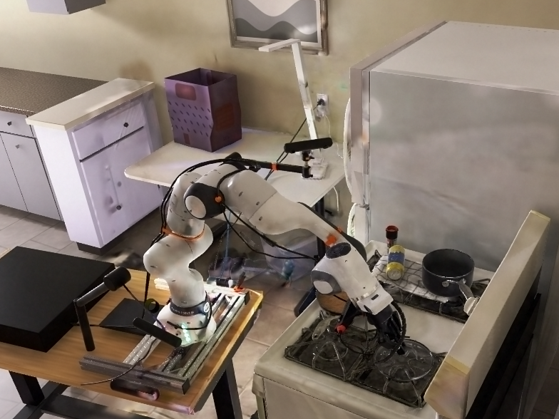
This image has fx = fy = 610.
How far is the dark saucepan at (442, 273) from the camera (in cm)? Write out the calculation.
Real size ≈ 15.8 cm
Edge pixels: (422, 273), (473, 274)
Size in the image = √((473 − 422)² + (274 − 273)²) = 51 px
Depth = focal length × real size / size in the image = 610 × 15.8 / 51 = 189.0 cm
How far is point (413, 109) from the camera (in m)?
1.964
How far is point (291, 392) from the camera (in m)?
1.736
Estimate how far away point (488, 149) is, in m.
1.901
